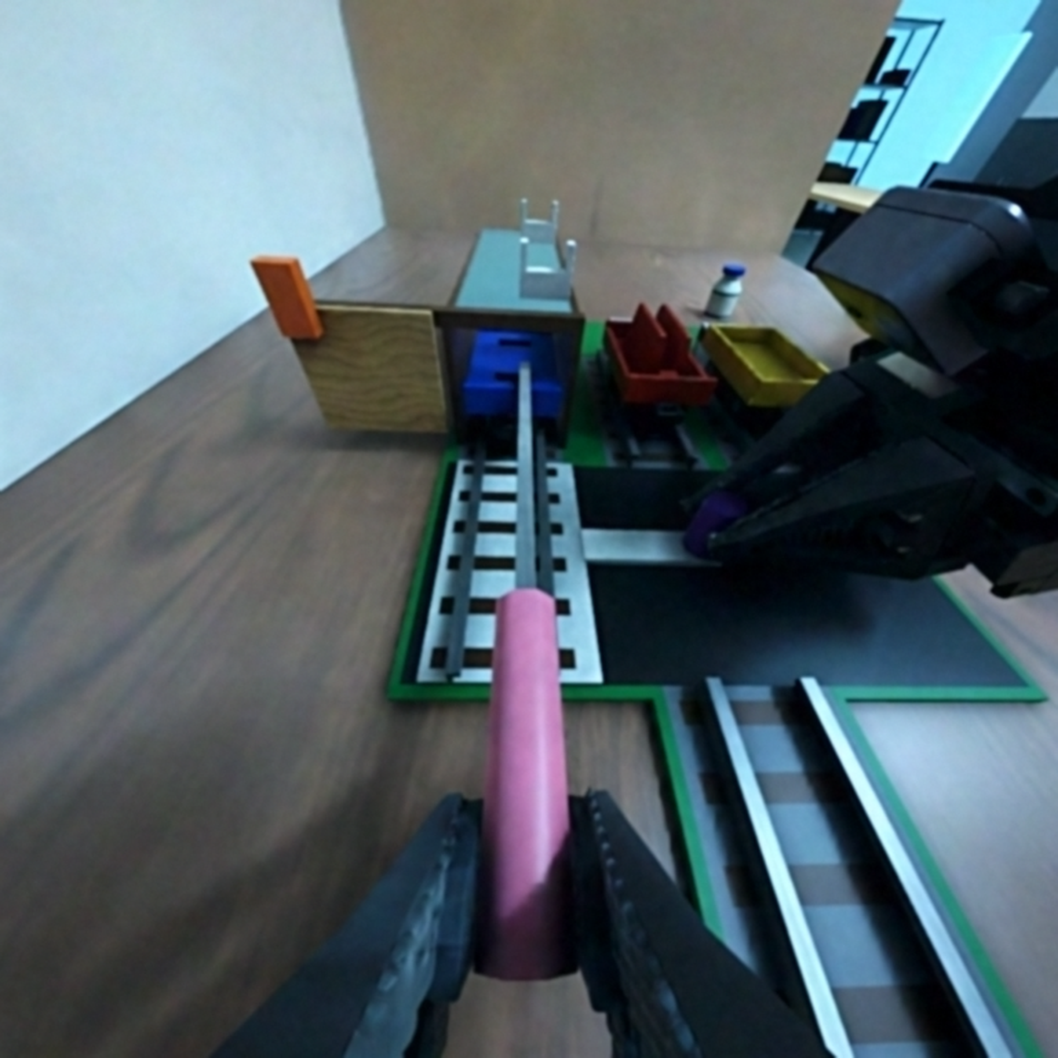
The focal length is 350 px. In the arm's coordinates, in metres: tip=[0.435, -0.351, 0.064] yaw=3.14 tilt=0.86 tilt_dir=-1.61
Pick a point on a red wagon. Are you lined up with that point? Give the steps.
Red wagon: at (638, 358)
Where the gripper would land, going straight down: (519, 829)
Error right in the picture ≈ 0.077 m
Error up in the picture ≈ 0.246 m
Picture right, in the arm's axes = (cos(yaw), sin(yaw)) = (cos(3.14), sin(3.14)) = (-1.000, 0.002)
Picture up, in the arm's axes = (-sin(yaw), cos(yaw)) = (-0.002, -1.000)
Move = error right × picture right + error up × picture up = 0.077 × (-1.000, 0.002) + 0.246 × (-0.002, -1.000) = (-0.077, -0.246) m
Target = tip + move = (0.435, -0.351) + (-0.077, -0.246) = (0.358, -0.597) m
Distance to move = √((-0.077)² + (-0.246)²) = 0.258 m
Lined up (within 0.02 m)? 0.258 ≥ 0.02, so no
